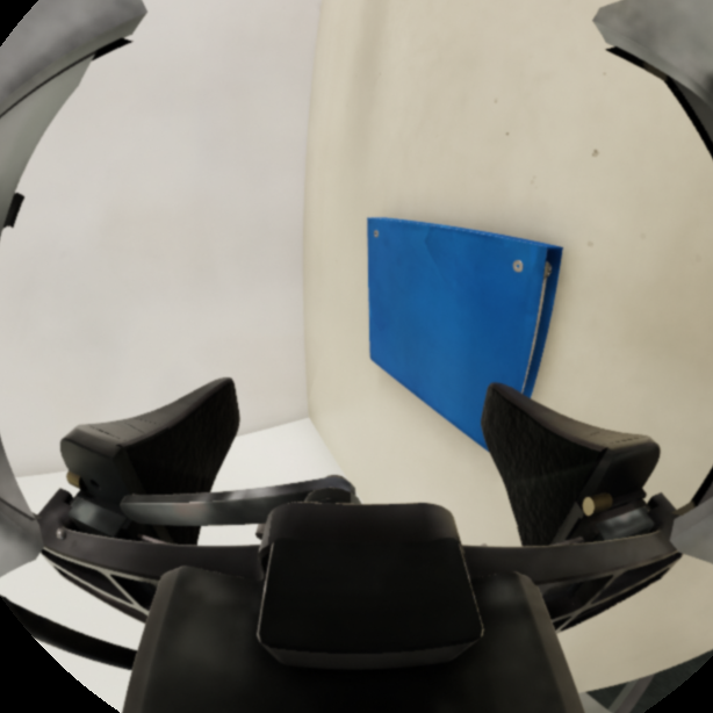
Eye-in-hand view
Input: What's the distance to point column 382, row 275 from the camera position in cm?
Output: Judging by eye, point column 382, row 275 is 28.9cm from the camera.
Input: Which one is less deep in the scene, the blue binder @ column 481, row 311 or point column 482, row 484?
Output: When the blue binder @ column 481, row 311 and point column 482, row 484 are compared by distance to the camera, the closer is the blue binder @ column 481, row 311.
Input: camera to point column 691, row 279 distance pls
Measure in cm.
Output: The camera sees point column 691, row 279 at a depth of 8.7cm.
